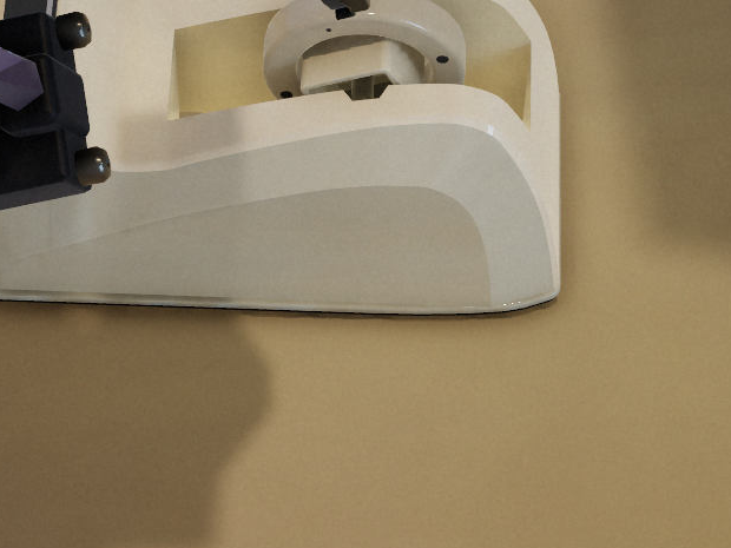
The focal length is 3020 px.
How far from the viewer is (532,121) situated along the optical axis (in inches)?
22.84

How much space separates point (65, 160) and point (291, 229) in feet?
0.656

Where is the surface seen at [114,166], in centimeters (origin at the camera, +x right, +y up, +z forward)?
(-4.8, 2.0, 57.4)

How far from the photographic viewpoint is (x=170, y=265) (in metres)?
0.590

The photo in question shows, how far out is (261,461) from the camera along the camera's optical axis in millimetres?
584

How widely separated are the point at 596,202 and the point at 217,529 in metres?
0.107

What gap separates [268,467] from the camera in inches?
22.96

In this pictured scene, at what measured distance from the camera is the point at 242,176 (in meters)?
0.571

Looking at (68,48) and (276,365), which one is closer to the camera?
(68,48)

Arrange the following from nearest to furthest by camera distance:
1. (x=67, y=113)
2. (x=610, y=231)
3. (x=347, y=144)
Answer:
(x=67, y=113) → (x=347, y=144) → (x=610, y=231)

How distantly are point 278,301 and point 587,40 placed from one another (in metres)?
0.093

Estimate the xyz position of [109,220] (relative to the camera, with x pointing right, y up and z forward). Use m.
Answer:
(-0.049, 0.010, 0.581)

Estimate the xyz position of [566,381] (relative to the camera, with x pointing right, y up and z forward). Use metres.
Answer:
(0.040, -0.021, 0.594)

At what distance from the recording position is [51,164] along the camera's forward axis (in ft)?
1.250

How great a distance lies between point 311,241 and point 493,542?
6.8 centimetres

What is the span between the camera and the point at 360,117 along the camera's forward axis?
563 millimetres

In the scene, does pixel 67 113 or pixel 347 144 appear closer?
pixel 67 113

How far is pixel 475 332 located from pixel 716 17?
0.095 meters

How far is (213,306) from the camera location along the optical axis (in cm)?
59.9

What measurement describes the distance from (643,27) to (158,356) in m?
0.129

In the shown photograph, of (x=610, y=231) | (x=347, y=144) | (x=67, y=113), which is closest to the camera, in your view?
(x=67, y=113)

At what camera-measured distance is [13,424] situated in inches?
23.12

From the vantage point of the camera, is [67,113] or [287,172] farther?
[287,172]
